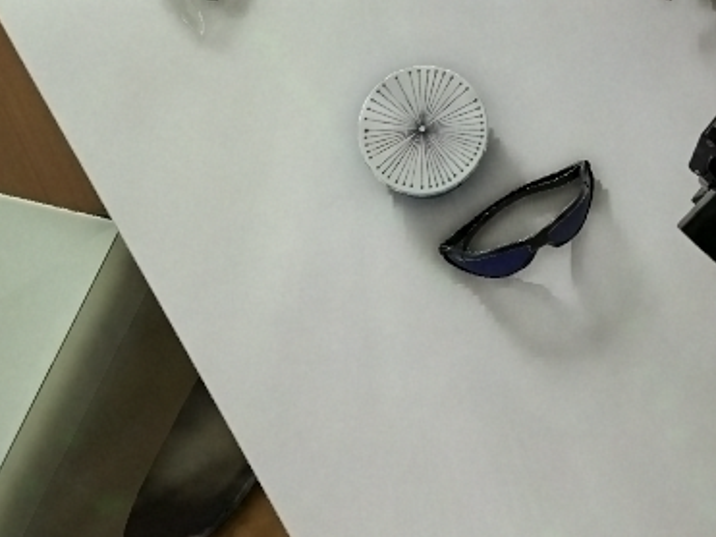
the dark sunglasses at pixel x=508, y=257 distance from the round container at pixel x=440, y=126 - 118 mm
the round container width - 104 mm
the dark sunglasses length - 128 mm
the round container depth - 1055 mm
